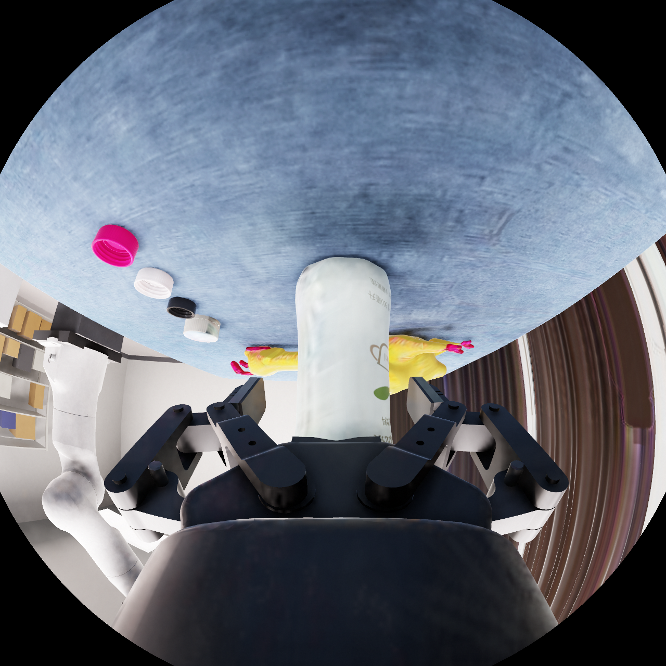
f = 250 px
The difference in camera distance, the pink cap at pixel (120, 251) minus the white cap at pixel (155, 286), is -5.1 centimeters.
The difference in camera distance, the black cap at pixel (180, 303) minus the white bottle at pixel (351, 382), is 6.9 centimeters.
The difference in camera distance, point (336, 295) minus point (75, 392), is -16.9 centimeters.
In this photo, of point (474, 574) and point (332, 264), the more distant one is point (332, 264).
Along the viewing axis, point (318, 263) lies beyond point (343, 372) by 2.4 centimeters.
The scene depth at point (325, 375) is 12.9 centimeters.
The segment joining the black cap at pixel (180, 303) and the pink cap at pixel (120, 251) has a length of 7.9 centimeters.
